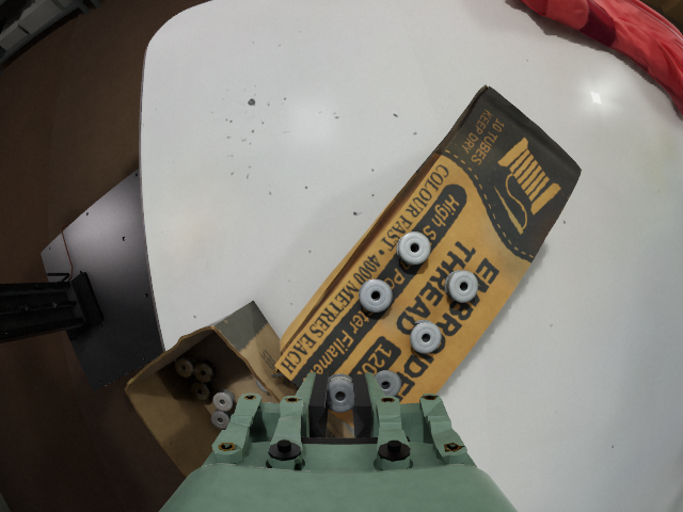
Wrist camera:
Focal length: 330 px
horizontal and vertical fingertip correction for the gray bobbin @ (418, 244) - 5.2 centimetres right / 9.1 centimetres up
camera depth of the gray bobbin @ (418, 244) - 21.1 centimetres
